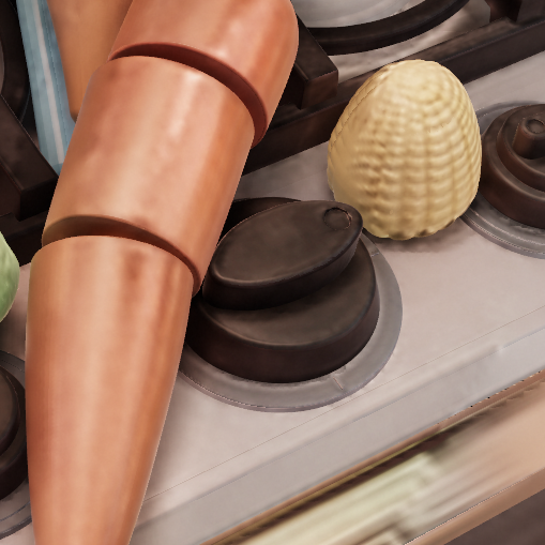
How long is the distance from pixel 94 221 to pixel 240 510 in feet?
0.22

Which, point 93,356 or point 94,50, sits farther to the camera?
point 94,50

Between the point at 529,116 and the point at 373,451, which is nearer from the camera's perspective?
the point at 373,451

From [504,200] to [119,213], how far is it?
0.11 meters

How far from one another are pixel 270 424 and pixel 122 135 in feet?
0.23

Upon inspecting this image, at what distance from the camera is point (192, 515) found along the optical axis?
0.38 m

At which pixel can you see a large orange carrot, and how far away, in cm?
(238, 51), 39.3 cm

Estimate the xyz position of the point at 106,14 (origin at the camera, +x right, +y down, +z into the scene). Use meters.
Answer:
(-0.037, -0.058, 0.417)

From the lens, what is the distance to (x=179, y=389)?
15.64 inches

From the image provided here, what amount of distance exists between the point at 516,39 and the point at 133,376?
159 mm

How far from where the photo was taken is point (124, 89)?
38.5 cm

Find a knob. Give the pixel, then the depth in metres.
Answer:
[527,168], 0.432 metres

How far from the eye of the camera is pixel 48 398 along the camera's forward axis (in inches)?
14.16

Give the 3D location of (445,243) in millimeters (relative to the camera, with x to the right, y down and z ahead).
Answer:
(40, -7, 434)

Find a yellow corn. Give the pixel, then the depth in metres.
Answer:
(389,155), 0.414 metres

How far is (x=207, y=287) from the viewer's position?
395mm

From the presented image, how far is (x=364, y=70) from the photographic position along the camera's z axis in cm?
46.4

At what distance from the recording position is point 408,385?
0.41m

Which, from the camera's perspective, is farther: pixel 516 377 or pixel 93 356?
pixel 516 377

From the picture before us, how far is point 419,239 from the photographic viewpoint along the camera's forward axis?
0.43 metres
